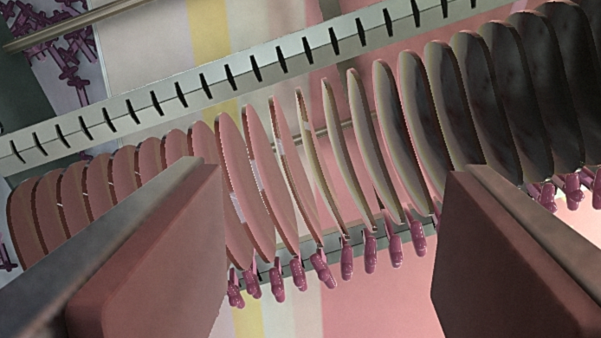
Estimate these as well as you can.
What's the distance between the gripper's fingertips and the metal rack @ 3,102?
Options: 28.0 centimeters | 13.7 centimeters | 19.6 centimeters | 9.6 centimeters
19.6 centimeters
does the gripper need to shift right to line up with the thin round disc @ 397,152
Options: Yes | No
Yes
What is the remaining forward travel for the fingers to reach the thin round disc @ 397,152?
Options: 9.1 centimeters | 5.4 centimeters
9.1 centimeters
